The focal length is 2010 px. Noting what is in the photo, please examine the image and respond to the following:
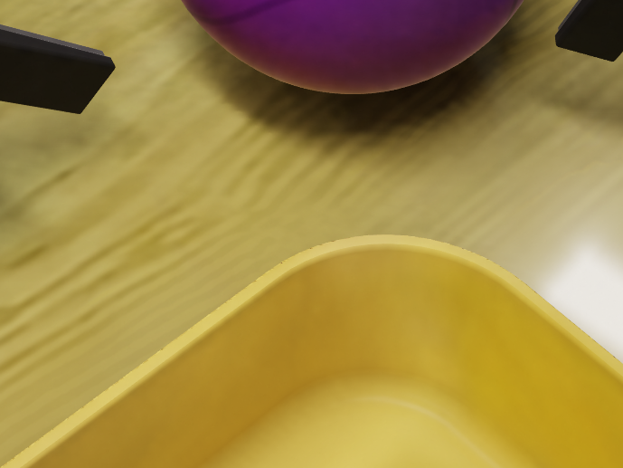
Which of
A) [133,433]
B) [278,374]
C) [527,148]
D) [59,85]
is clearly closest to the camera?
[133,433]

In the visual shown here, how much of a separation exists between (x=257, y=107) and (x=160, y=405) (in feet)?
0.52

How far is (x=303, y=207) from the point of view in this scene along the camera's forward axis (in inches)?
25.34

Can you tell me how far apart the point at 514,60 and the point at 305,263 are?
0.17 metres

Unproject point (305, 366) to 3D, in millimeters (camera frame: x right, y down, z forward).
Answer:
(-2, 38, 582)

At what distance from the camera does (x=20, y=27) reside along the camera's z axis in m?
0.68

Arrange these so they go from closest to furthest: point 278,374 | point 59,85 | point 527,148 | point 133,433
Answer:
1. point 133,433
2. point 278,374
3. point 59,85
4. point 527,148

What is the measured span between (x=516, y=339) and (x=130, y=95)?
0.18 meters

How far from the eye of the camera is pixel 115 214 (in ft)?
2.09

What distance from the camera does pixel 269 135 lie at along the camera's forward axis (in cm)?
66.1

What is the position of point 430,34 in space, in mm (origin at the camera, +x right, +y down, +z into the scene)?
(36, -60, 605)

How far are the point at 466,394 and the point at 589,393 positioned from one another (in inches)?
2.00

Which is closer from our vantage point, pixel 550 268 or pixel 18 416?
pixel 18 416

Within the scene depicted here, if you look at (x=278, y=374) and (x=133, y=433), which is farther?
(x=278, y=374)

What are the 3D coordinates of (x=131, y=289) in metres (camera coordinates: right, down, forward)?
(-0.055, 0.017, 0.619)

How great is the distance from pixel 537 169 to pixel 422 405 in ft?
0.35

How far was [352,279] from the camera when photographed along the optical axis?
564mm

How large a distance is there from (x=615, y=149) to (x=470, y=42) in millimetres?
77

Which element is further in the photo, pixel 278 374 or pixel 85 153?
pixel 85 153

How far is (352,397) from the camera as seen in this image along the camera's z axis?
0.59m

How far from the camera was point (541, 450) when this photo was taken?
57.4 centimetres

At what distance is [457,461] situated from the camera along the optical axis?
586 mm

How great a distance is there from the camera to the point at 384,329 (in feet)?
1.91
